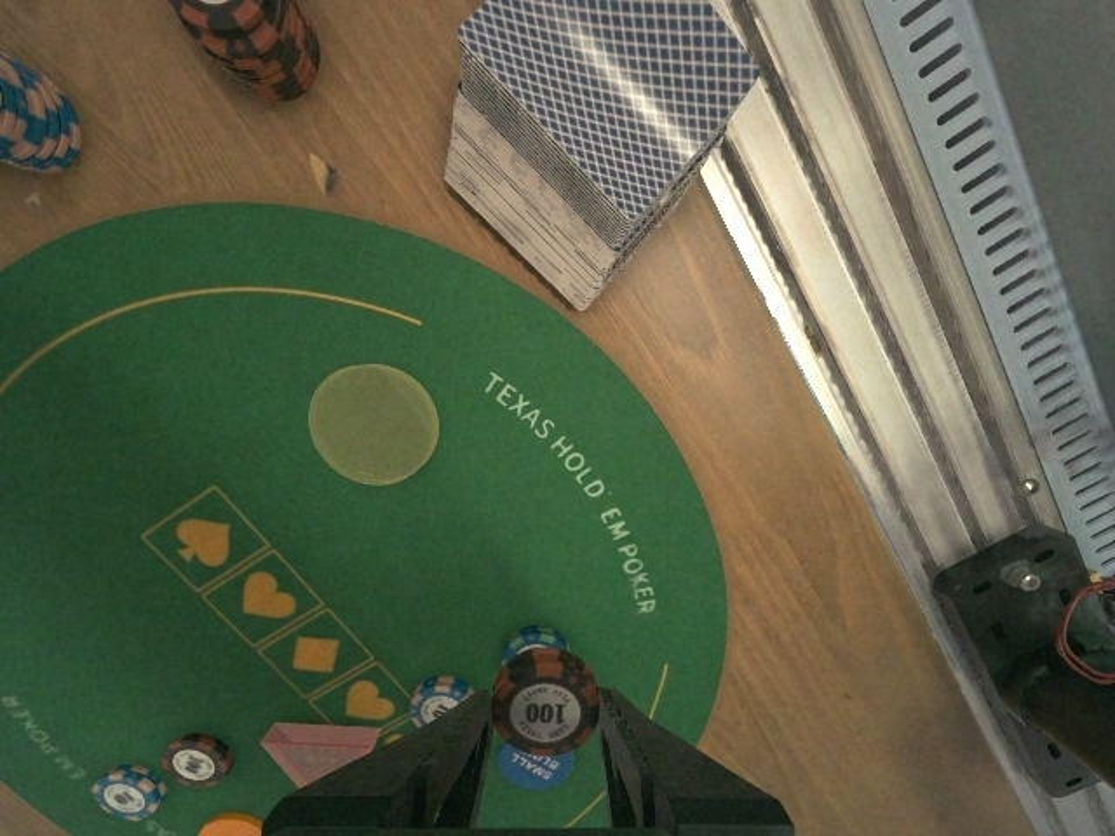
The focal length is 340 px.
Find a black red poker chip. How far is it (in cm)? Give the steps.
Location: (535, 727)
Opposite edges: (491, 707), (598, 707)
Apparent size = 598 - 491 = 107 px
Real size: about 3.9 cm
Depth = focal length * real size / apparent size = 340 * 3.9 / 107 = 12.4 cm
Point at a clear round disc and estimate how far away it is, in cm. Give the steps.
Location: (354, 410)
Opposite edges: (308, 424), (438, 424)
Apparent size = 438 - 308 = 130 px
Real size: about 6.1 cm
Depth = focal length * real size / apparent size = 340 * 6.1 / 130 = 16.0 cm
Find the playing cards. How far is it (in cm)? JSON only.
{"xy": [661, 72], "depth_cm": 11.5}
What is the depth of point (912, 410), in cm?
18.7
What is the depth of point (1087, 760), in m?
0.178
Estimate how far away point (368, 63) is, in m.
0.144
